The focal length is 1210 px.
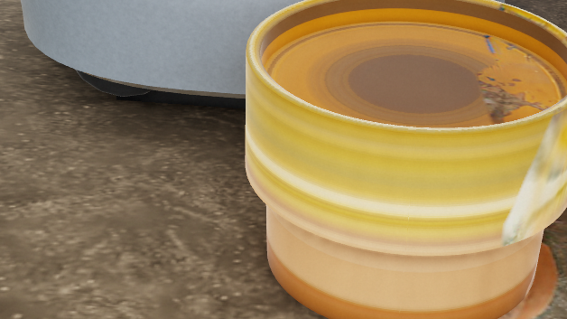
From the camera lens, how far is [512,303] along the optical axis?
104.0 cm

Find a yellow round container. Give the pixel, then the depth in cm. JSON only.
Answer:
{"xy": [349, 104], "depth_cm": 99.3}

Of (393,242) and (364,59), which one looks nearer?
(393,242)

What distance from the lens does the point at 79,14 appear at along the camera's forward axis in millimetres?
1239

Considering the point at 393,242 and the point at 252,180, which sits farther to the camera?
the point at 252,180

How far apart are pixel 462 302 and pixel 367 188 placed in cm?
14.9

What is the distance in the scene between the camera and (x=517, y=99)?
3.304ft

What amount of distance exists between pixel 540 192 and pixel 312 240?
0.189 m

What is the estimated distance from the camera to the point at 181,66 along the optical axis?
1.230 meters

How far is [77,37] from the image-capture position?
1.257m

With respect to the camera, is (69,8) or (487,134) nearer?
(487,134)

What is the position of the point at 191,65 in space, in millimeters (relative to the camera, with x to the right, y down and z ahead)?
(-93, -95, 1228)

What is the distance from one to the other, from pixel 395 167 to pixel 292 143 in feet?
0.289

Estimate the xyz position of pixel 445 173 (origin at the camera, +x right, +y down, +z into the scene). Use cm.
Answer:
(12.2, 1.0, 90.9)

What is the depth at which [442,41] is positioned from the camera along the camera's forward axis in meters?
1.108

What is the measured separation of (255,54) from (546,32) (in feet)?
0.870

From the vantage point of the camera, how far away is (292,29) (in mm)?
1094

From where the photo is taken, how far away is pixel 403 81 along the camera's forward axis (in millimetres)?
1032
